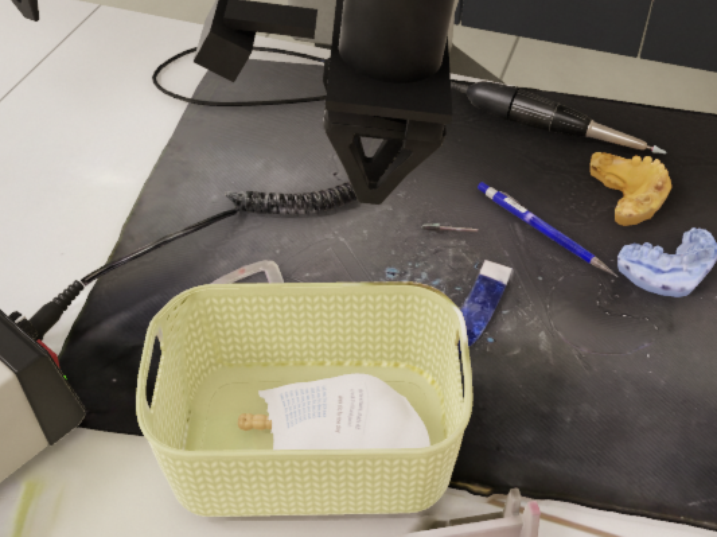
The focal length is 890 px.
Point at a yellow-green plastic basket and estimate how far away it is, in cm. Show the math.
Position in the image: (213, 456)
Endpoints: (136, 401), (471, 395)
Span in the image = sqrt((471 - 136)^2 + (401 - 395)^2) = 335 px
Real span ≈ 18.2 cm
Distance = focal length * real span / span in the image = 890 * 18.2 / 335 = 48.4 cm
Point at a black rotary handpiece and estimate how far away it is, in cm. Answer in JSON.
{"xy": [519, 113], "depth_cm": 74.9}
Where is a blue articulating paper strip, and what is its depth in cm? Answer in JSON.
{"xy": [491, 284], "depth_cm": 62.9}
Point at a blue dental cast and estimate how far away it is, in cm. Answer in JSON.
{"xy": [686, 263], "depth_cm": 61.5}
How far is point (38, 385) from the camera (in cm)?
50.5
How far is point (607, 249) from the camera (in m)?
0.66
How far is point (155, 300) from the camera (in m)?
0.63
